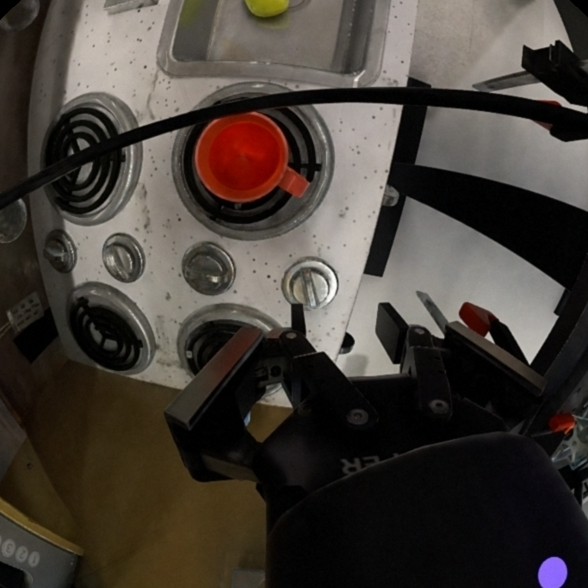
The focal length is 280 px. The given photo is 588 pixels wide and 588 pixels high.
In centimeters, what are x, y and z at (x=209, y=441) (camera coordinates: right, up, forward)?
(-2.4, -4.2, 7.0)

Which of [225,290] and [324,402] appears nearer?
[324,402]

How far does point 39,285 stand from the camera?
25.7cm

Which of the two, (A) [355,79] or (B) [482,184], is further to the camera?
(B) [482,184]

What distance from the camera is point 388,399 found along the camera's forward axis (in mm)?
84

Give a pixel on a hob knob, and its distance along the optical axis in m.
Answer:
(204, 269), 0.242 m

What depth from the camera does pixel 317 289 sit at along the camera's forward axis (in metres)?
0.25

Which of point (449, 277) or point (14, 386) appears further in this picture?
point (449, 277)

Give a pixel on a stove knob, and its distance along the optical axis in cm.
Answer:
[309, 285], 24.0 cm

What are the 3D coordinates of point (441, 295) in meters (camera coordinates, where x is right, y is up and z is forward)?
(0.519, -0.003, 0.901)

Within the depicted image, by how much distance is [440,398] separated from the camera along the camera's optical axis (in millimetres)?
74

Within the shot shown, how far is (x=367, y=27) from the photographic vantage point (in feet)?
0.50

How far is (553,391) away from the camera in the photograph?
0.462 ft

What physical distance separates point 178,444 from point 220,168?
0.14 m

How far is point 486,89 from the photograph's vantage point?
7.23 inches

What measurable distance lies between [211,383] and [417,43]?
939 mm

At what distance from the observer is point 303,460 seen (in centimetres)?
6.4

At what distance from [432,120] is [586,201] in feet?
2.72

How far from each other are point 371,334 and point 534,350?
937 mm
